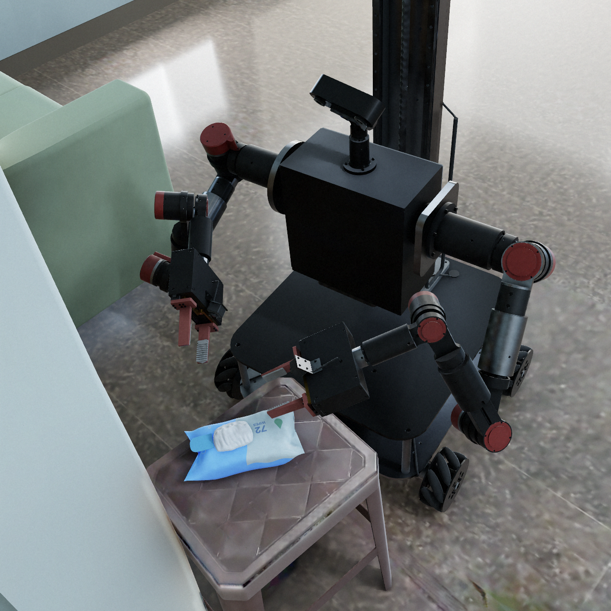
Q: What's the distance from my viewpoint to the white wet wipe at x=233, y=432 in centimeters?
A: That's 127 centimeters.
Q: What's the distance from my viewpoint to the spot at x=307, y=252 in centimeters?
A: That's 159 centimeters.
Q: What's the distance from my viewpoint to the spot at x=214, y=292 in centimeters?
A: That's 130 centimeters.
